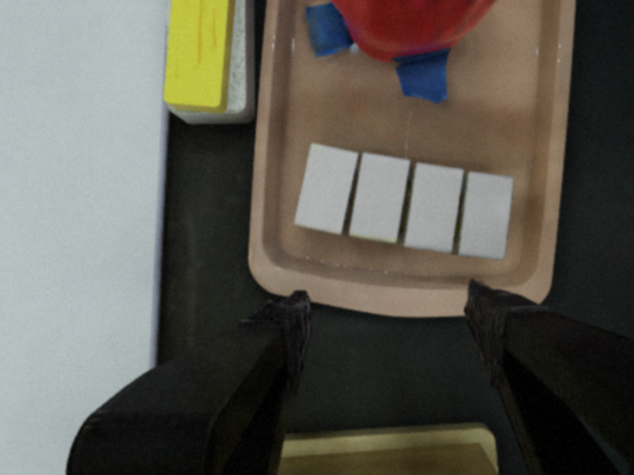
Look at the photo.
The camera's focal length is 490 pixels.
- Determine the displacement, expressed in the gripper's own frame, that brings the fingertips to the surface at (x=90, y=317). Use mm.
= 139 left; 63 down; 73 forward
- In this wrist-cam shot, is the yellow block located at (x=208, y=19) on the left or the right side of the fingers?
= left
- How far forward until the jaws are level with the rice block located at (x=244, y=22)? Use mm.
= 128
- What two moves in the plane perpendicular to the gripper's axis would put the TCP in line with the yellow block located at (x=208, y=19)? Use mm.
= 73 left; 68 up
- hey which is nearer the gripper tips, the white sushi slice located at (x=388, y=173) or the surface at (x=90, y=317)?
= white sushi slice located at (x=388, y=173)
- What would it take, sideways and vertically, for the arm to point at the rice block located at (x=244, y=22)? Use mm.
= 59 left; 66 up
